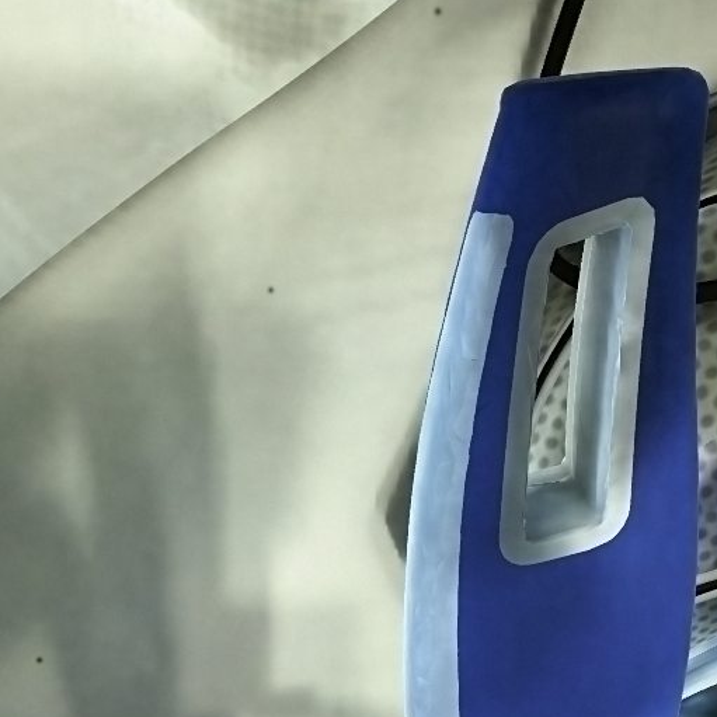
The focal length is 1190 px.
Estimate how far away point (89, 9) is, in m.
0.232
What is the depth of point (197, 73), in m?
0.239
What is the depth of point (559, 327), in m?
0.246
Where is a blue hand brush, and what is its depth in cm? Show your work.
Pixel: (511, 633)
Edges: (407, 559), (697, 575)
Apparent span = √((697 - 407)² + (575 - 559)²) = 290 px
True span ≈ 2.8 cm
Depth = focal length · true span / apparent span = 1190 · 2.8 / 290 = 11.5 cm
